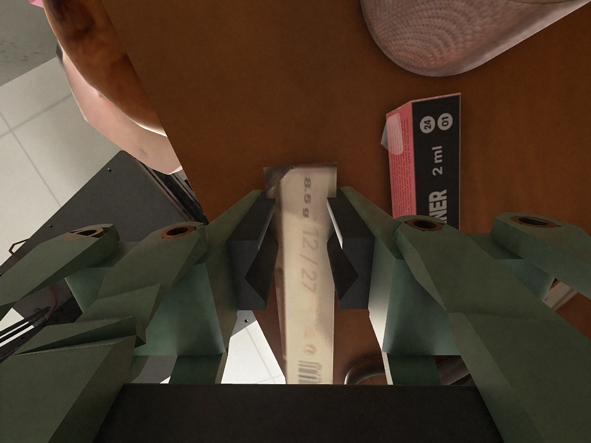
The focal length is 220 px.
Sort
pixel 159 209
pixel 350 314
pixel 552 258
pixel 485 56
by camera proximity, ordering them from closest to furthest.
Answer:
1. pixel 552 258
2. pixel 485 56
3. pixel 350 314
4. pixel 159 209

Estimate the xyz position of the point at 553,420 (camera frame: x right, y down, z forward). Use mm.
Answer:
(16, 12, 13)

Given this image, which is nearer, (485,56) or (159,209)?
(485,56)

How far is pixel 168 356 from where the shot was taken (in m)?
0.624

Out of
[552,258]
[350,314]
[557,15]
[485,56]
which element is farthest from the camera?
[350,314]

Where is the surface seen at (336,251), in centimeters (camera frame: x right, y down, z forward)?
(1.4, 1.0, 7.4)

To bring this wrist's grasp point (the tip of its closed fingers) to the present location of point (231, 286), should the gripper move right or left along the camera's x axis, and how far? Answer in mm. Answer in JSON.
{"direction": "left", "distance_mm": 19}

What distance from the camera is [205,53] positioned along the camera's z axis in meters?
0.110

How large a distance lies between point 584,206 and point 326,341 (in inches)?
6.38

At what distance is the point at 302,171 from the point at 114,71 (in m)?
0.153

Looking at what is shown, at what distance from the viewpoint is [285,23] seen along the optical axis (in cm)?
10.6

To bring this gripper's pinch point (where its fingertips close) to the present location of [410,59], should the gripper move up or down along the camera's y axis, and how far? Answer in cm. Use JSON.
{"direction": "up", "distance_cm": 7.1}

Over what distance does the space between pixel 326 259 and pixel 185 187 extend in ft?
2.093

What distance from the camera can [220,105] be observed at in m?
0.116

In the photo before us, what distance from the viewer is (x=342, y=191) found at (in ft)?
0.297

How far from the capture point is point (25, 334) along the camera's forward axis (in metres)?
0.483

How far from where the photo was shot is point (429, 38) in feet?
0.275

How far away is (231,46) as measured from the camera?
0.109 m

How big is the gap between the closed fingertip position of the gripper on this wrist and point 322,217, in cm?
1.6

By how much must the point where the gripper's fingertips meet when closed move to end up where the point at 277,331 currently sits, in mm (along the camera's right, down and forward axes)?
(-15, 79, 50)

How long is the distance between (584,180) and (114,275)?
0.673 ft

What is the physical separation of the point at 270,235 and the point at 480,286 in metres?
0.068

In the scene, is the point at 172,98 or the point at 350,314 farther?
the point at 350,314

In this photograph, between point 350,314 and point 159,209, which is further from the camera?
point 159,209

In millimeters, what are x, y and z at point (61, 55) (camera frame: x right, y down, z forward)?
(-242, -171, 223)

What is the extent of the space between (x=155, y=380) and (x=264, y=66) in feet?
2.869

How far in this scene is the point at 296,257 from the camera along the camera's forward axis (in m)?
0.091
